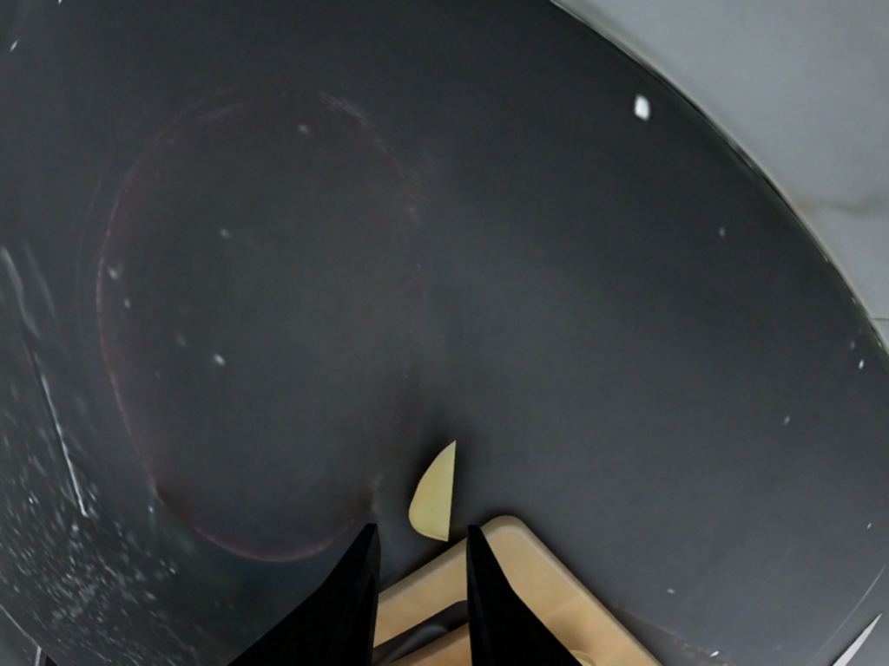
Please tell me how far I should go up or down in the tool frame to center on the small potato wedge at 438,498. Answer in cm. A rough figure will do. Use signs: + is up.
-3
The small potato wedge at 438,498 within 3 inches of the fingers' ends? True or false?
true
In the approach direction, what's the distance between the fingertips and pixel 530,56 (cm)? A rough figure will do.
12
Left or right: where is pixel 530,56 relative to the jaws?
right
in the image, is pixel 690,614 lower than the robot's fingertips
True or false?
true
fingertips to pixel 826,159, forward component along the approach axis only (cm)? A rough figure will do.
6
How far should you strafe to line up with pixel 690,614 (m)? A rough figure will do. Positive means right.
+0.15
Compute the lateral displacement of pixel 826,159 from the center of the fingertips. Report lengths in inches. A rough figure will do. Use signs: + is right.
+7
